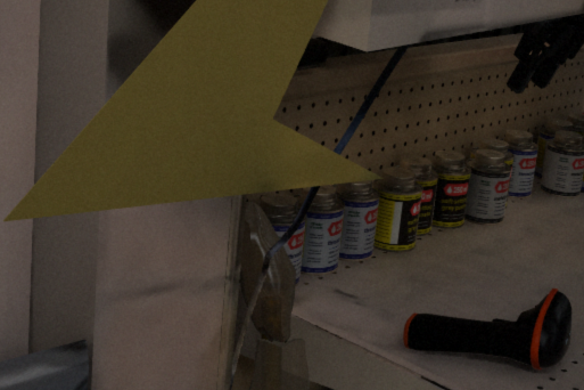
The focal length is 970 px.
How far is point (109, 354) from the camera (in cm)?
85.9
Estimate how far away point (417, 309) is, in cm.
108.6
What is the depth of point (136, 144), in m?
0.504
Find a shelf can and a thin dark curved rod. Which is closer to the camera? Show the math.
Shelf can: at (560, 180), depth ≈ 154.3 cm
Thin dark curved rod: at (270, 251), depth ≈ 90.8 cm
Compare the depths: 90.8 < 154.3
Answer: thin dark curved rod
